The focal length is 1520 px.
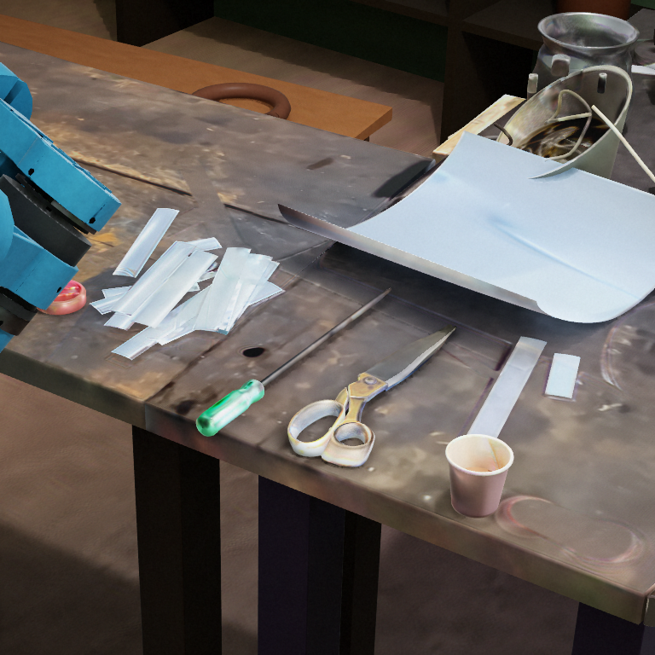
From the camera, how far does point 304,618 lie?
1.463 meters

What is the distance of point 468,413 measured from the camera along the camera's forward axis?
1.259 m

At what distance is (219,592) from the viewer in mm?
1572

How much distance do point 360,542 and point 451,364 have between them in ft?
1.988

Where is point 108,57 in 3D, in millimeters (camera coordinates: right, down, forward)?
(-449, -554, 3123)

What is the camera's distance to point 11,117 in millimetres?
1069

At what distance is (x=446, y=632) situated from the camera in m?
2.392

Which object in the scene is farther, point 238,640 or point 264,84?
point 264,84

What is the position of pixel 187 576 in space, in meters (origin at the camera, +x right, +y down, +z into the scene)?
(-0.139, 0.247, 1.509)

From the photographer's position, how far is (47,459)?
2752mm

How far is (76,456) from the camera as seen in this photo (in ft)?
9.058

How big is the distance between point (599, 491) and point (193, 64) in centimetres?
209.8

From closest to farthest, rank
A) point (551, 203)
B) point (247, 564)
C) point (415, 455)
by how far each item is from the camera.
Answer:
point (415, 455) < point (551, 203) < point (247, 564)

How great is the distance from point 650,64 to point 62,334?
36.60 inches

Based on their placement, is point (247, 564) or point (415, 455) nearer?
point (415, 455)

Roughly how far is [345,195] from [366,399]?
15.61 inches

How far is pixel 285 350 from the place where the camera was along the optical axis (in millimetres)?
1335
